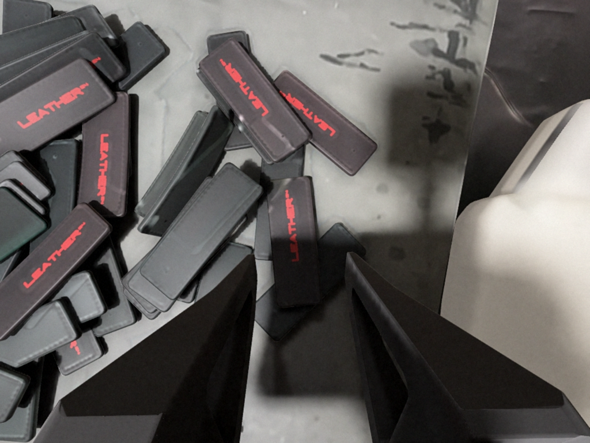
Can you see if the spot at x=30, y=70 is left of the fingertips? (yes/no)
Yes.
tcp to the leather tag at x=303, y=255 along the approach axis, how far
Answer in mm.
16 mm.
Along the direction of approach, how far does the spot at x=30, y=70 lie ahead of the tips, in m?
0.054 m.
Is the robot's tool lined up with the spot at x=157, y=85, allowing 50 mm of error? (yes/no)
No.
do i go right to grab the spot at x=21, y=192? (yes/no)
No.
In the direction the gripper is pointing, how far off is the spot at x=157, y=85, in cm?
7.7 cm.
